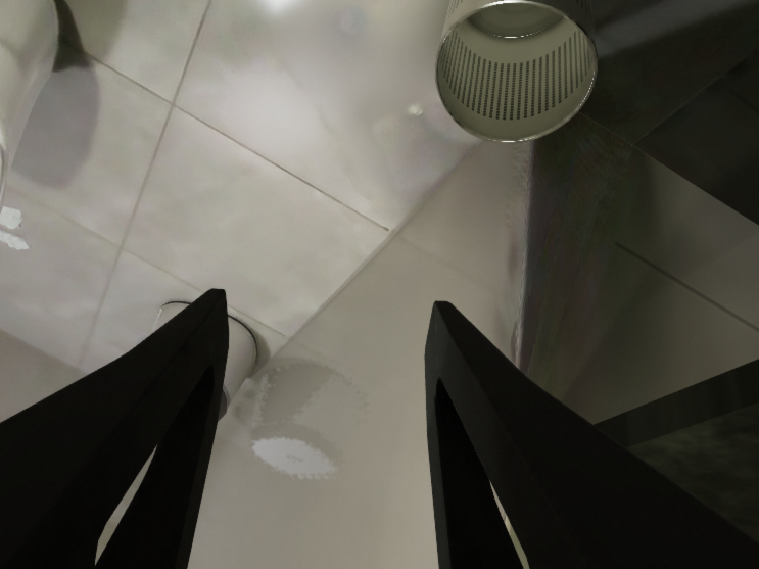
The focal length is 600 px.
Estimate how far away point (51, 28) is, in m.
1.23
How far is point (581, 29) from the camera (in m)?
0.70
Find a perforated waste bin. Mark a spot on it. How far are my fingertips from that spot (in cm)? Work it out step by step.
Where the fingertips would meet: pixel (327, 319), depth ≈ 11.9 cm
Perforated waste bin: pixel (484, 58), depth ≈ 98.5 cm
Ahead = object depth - fingertip depth = 98.5 - 11.9 = 86.6 cm
Right of the fingertips ≈ 30.5 cm
Down from the fingertips ≈ -36.2 cm
Total distance = √(ahead² + right² + down²) = √(86.6² + 30.5² + (-36.2)²) = 98.7 cm
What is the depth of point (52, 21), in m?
1.23
